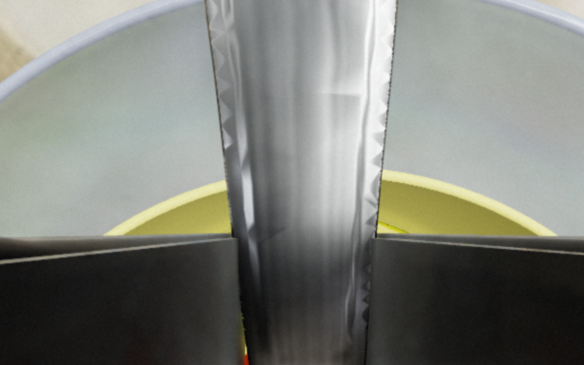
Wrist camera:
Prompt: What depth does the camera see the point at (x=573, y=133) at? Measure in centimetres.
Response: Estimated at 11.9 cm.

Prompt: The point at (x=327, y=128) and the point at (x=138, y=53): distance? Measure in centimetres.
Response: Roughly 5.2 cm in a straight line.

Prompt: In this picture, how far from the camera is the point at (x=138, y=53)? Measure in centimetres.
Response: It's roughly 10.8 cm from the lens.

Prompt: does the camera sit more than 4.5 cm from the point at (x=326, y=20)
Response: Yes.

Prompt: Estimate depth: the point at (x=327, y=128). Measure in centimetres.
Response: The depth is 6.8 cm.

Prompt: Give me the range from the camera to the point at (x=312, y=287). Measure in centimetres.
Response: About 7.1 cm from the camera.

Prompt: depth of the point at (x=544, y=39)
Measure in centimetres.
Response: Close to 10.3 cm.

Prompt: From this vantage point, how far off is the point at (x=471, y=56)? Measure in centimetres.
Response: I'd estimate 11.3 cm.

